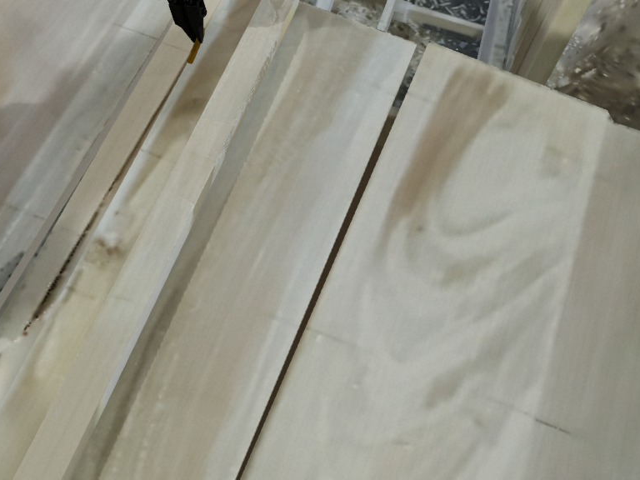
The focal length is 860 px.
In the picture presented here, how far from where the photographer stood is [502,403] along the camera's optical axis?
787 millimetres

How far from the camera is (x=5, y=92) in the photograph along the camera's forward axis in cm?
91.2

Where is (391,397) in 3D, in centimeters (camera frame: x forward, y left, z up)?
(77.4, -6.4, -14.2)

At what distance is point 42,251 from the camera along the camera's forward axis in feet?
2.688

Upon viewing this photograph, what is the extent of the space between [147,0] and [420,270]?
1.528 ft

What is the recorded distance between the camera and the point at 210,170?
83.5cm

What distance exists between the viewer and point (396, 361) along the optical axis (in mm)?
794

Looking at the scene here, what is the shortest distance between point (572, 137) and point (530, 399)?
0.326m

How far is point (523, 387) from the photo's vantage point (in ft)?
2.619

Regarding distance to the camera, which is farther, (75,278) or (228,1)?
(228,1)

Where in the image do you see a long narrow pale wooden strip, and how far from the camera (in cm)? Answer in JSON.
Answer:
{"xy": [179, 199], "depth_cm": 81.3}

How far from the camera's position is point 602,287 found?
868mm

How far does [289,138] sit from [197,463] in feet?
1.177

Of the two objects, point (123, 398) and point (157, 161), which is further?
point (157, 161)

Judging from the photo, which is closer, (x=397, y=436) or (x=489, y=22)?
(x=397, y=436)

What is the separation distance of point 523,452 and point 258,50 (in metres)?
0.491

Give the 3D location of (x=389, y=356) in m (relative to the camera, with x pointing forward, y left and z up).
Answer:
(0.795, -0.064, -0.107)

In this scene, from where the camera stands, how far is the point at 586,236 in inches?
35.38
